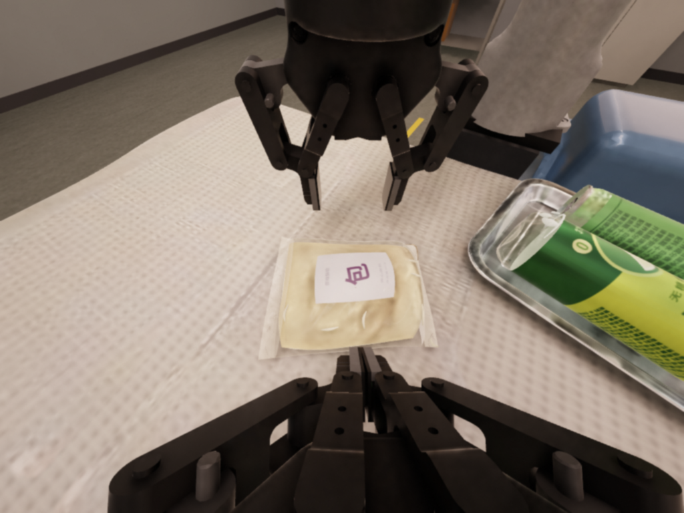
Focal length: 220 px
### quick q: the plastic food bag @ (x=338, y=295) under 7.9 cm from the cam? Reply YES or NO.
NO

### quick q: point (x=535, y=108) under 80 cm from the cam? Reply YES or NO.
YES

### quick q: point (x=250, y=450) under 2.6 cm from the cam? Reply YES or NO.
NO

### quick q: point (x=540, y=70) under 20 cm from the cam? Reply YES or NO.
NO

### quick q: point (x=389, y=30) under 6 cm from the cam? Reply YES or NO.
NO

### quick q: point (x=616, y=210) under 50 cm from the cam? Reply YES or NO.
YES

